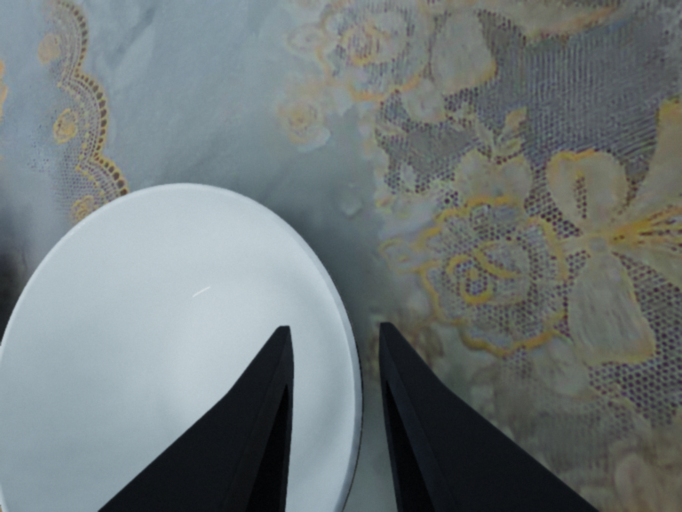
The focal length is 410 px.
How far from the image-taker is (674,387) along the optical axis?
0.463 ft

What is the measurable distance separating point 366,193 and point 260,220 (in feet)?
0.225

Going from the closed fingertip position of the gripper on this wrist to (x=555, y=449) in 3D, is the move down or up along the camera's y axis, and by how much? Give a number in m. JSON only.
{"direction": "down", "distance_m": 0.047}

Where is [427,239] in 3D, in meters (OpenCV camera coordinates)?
(0.037, -0.007, 0.174)

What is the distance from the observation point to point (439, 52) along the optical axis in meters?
0.187

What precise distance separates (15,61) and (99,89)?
0.264 ft

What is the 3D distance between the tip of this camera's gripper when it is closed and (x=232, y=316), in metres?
0.085

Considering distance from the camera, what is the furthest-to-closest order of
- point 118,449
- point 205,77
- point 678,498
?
point 205,77
point 118,449
point 678,498

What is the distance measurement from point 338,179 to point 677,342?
143 millimetres

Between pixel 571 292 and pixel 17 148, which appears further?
pixel 17 148

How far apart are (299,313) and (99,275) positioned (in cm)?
7.9

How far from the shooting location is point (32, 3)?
276 millimetres

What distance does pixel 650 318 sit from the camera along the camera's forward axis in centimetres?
14.7

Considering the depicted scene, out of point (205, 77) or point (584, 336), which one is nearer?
point (584, 336)

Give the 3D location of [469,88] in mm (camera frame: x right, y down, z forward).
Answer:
(56, -73, 180)

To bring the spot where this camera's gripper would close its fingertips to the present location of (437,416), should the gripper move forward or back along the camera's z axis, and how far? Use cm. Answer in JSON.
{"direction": "back", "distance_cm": 4.6}

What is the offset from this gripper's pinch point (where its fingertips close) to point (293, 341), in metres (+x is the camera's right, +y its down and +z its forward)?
(-0.019, 0.013, 0.061)

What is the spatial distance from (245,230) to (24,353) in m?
0.090

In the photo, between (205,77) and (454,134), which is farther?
(205,77)

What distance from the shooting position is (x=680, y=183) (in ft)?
0.496

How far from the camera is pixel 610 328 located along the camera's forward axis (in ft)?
0.490

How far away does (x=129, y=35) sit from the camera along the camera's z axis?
9.64 inches

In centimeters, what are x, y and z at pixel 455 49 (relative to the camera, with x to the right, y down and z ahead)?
(5.1, -9.3, 18.5)

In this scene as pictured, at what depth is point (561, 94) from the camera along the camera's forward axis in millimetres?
169

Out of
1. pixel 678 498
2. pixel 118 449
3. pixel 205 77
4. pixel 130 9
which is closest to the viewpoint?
pixel 678 498

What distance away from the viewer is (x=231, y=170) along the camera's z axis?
8.18 inches

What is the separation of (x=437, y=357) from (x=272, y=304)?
0.238 ft
